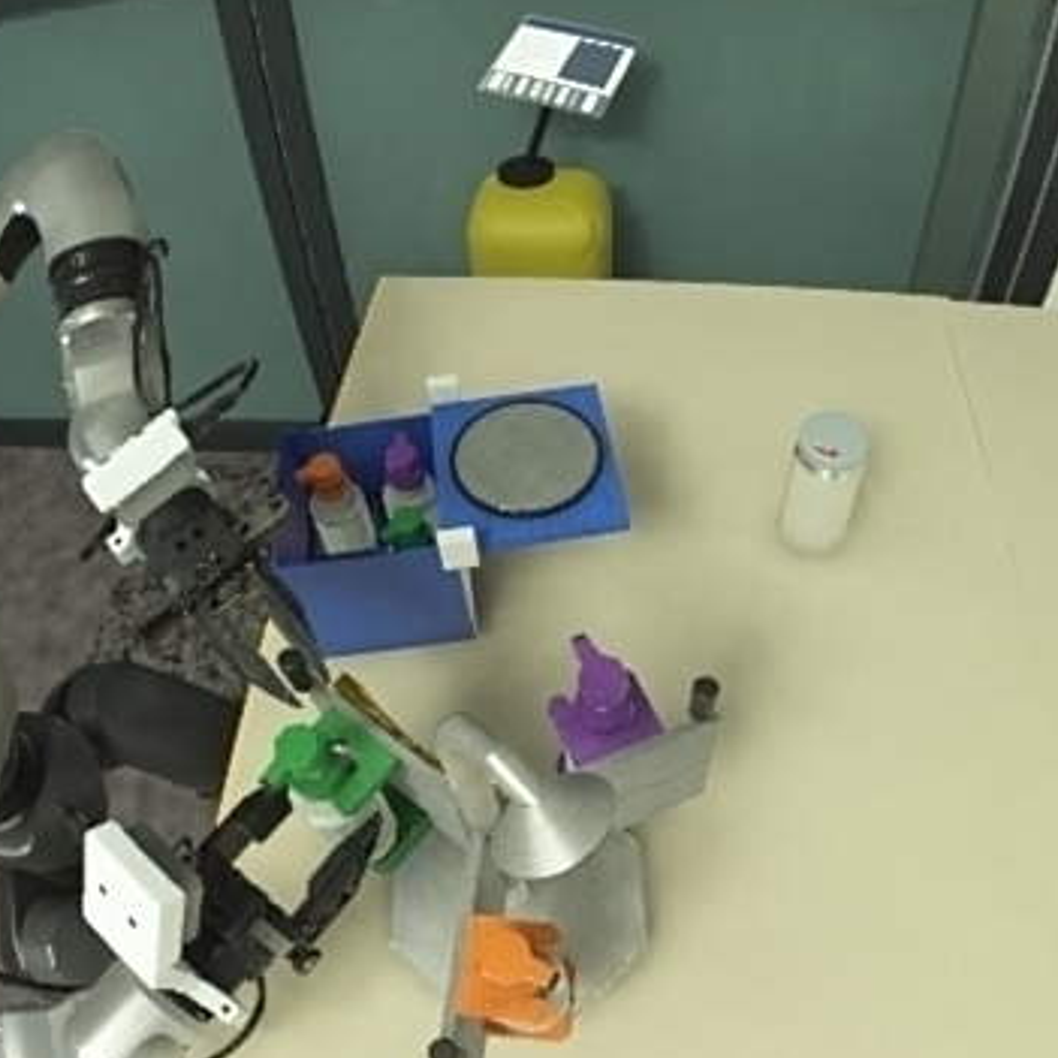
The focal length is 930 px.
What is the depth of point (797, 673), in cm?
65.0
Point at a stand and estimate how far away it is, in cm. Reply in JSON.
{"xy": [553, 848], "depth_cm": 28.7}
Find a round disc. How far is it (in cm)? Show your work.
Pixel: (495, 456)
Opposite edges: (449, 459), (602, 459)
Apparent span = 602 − 449 = 153 px
Actual span ≈ 10.3 cm
Depth = focal length × actual span / apparent span = 930 × 10.3 / 153 = 62.6 cm
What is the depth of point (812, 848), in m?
0.56
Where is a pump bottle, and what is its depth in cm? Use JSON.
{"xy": [311, 791], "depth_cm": 38.8}
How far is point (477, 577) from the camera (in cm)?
70.2
